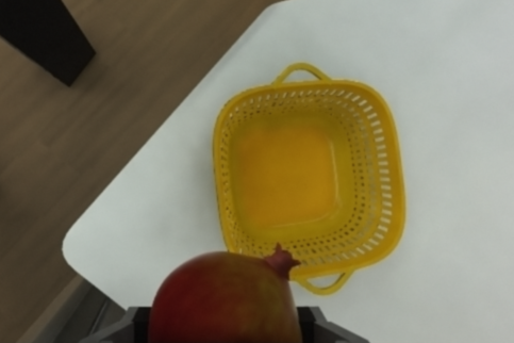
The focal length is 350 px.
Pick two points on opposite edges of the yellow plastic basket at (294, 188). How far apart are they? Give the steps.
Real span ≈ 20.0 cm
Opposite edges: (216, 191), (402, 167)
Span in pixels = √((402 - 216)² + (191 - 167)²) = 188 px
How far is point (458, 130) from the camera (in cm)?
46.8
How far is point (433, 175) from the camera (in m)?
0.459
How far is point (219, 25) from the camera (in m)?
1.189
